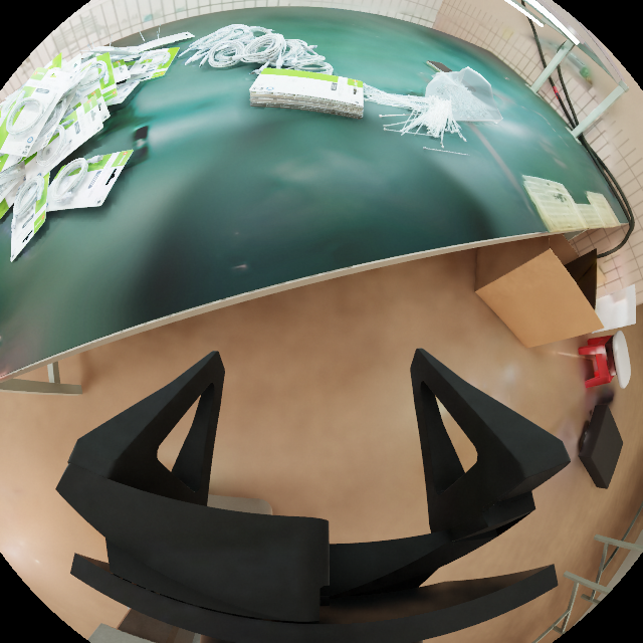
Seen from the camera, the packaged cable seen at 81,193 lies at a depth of 24.1 centimeters.
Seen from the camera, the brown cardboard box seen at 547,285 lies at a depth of 81.7 centimeters.
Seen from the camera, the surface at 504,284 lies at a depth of 99.4 centimeters.
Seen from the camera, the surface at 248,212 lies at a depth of 27.9 centimeters.
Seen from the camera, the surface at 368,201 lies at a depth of 30.5 centimeters.
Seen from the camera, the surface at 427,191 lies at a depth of 32.7 centimeters.
